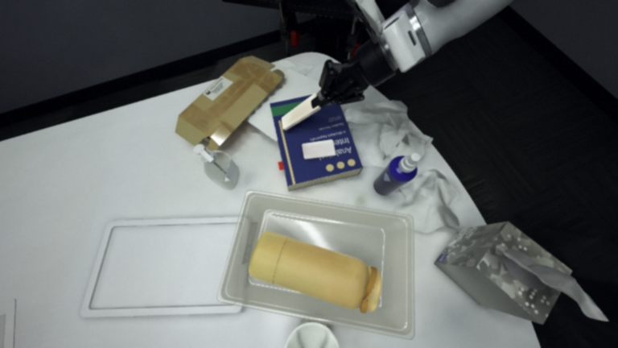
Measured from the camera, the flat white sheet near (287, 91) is 57.9 cm away.
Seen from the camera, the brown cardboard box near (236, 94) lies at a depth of 55.4 cm.
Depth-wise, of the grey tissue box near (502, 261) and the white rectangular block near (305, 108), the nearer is the grey tissue box.
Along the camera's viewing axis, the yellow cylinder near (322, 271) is 37.4 cm out.
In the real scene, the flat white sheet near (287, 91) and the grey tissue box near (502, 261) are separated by 57.7 cm, point to point.
